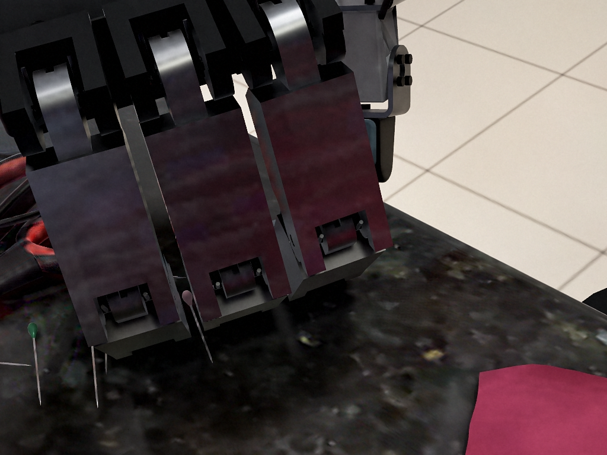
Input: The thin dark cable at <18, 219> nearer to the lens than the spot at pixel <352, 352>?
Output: No
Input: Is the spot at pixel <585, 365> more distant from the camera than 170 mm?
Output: Yes
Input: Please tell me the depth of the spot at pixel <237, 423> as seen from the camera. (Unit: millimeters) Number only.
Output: 357
